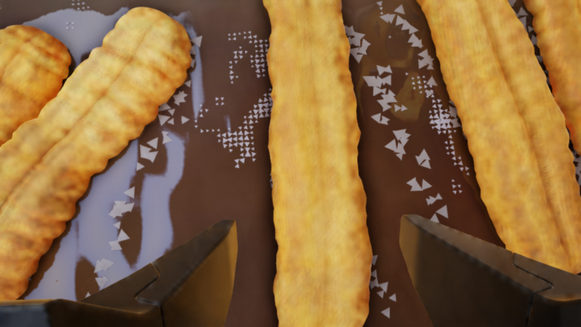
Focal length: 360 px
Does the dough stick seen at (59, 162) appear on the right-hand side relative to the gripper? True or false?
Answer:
False
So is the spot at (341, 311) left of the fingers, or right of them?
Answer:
Right
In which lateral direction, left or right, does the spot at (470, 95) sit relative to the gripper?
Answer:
Right
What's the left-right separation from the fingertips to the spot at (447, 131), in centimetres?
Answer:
Right: 7.9 centimetres
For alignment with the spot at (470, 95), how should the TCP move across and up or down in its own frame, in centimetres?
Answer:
Right: 8.7 centimetres, up: 3.2 centimetres
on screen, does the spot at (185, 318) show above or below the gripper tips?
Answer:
Below
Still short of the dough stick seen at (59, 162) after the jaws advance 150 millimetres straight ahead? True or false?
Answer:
False
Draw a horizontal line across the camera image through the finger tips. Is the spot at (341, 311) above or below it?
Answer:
Below
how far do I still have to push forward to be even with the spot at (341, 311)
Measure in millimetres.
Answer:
36 millimetres
